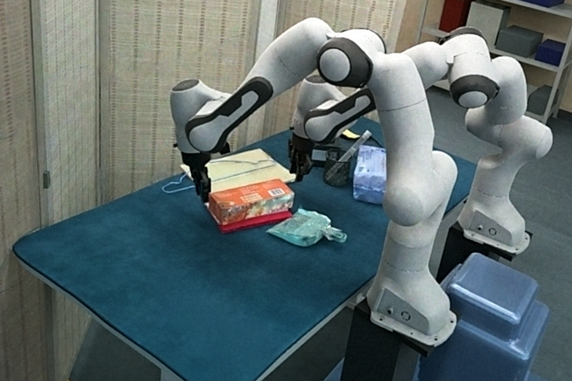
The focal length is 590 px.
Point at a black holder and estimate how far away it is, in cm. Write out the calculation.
Position in the image: (341, 172)
Edges: (335, 186), (340, 149)
Size in the image = sqrt((340 - 335)^2 + (186 - 149)^2) = 37 px
Real size ≈ 12.7 cm
Depth = focal length * real size / size in the image = 590 * 12.7 / 37 = 202.5 cm
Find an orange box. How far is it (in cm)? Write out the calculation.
Position in the image: (273, 190)
Edges: (210, 210), (291, 190)
Size in the image = sqrt((291 - 210)^2 + (210 - 190)^2) = 83 px
Real size ≈ 23.8 cm
Depth = focal length * real size / size in the image = 590 * 23.8 / 83 = 169.2 cm
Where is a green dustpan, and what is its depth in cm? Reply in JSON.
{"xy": [306, 225], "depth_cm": 163.2}
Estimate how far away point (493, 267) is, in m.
1.614
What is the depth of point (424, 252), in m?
1.333
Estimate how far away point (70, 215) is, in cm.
176.3
